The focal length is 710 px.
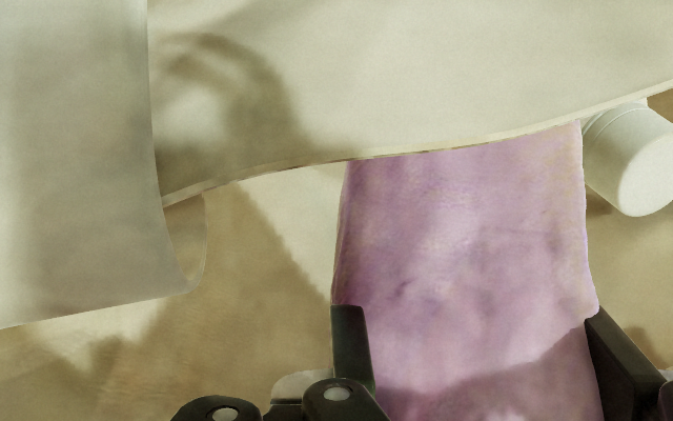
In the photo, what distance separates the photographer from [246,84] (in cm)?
10.5

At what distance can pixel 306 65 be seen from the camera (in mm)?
111

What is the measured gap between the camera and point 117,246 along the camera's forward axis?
63 mm

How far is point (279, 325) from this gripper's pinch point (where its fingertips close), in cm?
8.0

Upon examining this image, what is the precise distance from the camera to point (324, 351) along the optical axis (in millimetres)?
225

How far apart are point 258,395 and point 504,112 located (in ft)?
0.387

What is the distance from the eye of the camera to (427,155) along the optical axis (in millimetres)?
176

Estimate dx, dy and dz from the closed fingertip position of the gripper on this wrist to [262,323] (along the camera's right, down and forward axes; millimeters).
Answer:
(-54, 6, 61)

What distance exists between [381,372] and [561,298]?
44mm

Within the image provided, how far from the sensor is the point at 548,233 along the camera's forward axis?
166 mm

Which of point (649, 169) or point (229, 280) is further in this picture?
point (229, 280)

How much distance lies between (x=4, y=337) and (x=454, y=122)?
0.138 metres

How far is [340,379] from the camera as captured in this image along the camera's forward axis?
0.123 m

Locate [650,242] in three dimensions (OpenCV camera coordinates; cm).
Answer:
(10.2, 1.0, 23.0)

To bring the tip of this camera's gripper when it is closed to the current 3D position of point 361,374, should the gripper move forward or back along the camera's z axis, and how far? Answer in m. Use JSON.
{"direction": "back", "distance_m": 0.038}

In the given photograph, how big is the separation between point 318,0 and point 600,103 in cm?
5.6

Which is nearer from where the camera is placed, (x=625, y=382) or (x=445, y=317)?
(x=625, y=382)

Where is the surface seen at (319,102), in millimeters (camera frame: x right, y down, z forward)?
(-2, -15, 102)

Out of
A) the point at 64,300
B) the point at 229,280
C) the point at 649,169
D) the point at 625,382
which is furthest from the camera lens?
the point at 229,280

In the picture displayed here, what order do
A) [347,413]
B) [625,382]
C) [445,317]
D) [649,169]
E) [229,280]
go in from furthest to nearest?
[229,280], [649,169], [445,317], [625,382], [347,413]

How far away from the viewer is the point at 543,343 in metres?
0.152

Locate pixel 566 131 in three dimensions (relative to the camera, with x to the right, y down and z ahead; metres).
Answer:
(0.059, -0.020, 0.181)

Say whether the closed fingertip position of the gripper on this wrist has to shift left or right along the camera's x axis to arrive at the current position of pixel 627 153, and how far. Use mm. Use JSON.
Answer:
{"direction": "right", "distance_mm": 59}

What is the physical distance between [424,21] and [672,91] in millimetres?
193

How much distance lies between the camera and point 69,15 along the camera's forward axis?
0.170 ft

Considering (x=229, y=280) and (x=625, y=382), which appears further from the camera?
(x=229, y=280)

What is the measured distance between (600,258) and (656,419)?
0.377 ft
